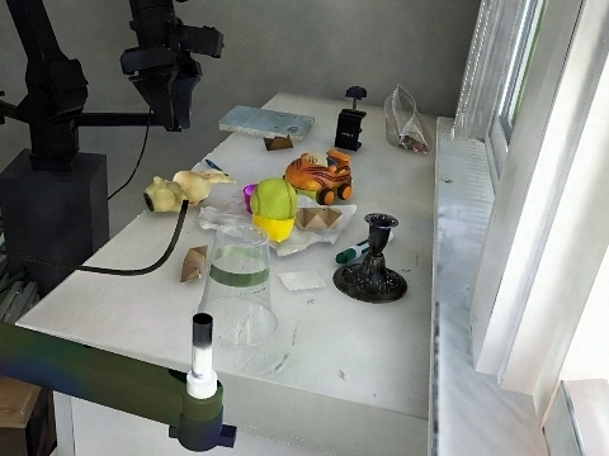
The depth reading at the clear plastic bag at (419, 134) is 1295 millimeters.
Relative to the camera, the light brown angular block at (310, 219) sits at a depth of 885 millimeters.
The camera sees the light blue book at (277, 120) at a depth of 1341 millimeters.
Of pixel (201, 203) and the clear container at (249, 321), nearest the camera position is the clear container at (249, 321).
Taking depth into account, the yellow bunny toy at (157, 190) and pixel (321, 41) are 865 millimeters apart.
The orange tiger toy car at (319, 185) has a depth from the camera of 974 millimeters.
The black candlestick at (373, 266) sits 758 millimeters from the camera.
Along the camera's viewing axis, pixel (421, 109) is 1605 millimeters out.
